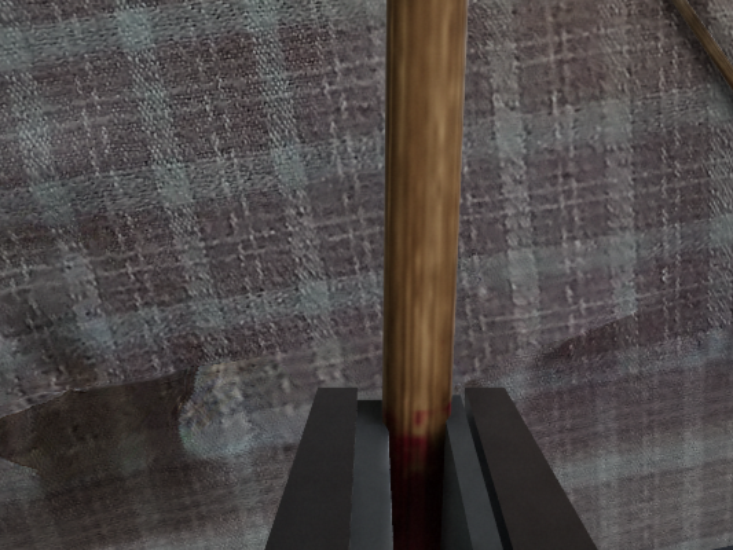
> Please report how much more distance separates the camera from the spot at pixel (695, 21) than from the red end wooden chopstick at (413, 36). [m] Roughly is fine. Just the number.
0.19
> Tell me the distance between the camera and the spot at pixel (315, 465). [m] Roughly is fine. Just the number.
0.06
> Kindly provide the distance between the red end wooden chopstick at (413, 36) and the spot at pixel (417, 469). [m] Roughly is fine. Just the number.
0.04
> Is the separation between the spot at pixel (418, 28) and the camera under 0.09 meters? Answer yes or no.
yes
> Judge whether the spot at pixel (484, 393) lies more than 0.2 meters away from the camera. Answer yes or no.
no
> At what distance from the camera does the spot at pixel (417, 469) appear? [m] Roughly is fine. Just the number.
0.06
> What's the camera's distance to the spot at pixel (425, 384)? [m] Roughly is fine. Just the number.
0.06
